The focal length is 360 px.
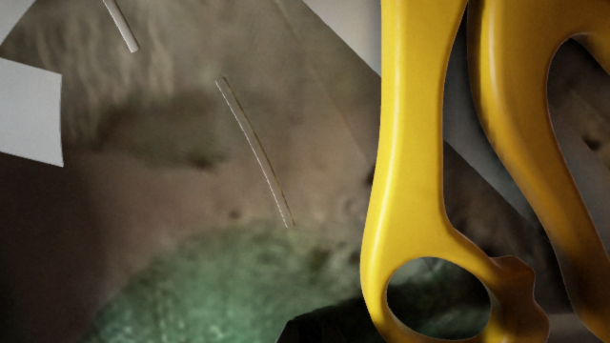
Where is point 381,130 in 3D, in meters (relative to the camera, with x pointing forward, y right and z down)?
(0.072, 0.016, -0.008)

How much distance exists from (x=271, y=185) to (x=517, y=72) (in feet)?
0.18

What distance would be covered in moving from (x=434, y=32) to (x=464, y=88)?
1.9 cm

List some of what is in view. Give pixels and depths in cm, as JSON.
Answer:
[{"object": "thin strip", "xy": [268, 171], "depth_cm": 8.2}, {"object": "yellow handled scissors", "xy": [403, 232], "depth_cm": 7.1}]

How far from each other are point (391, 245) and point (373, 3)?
0.05 meters

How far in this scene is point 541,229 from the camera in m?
0.09

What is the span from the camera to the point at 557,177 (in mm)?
70

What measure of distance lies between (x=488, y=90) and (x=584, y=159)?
0.04 meters

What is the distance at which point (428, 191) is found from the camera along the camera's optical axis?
69 mm

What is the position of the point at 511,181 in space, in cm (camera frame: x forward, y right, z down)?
(8.2, 4.8, 0.2)

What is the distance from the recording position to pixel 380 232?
0.234ft

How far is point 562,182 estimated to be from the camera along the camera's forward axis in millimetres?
71

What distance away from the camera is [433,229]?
0.07m

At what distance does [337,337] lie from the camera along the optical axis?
87 mm

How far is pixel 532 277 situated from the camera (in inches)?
3.02
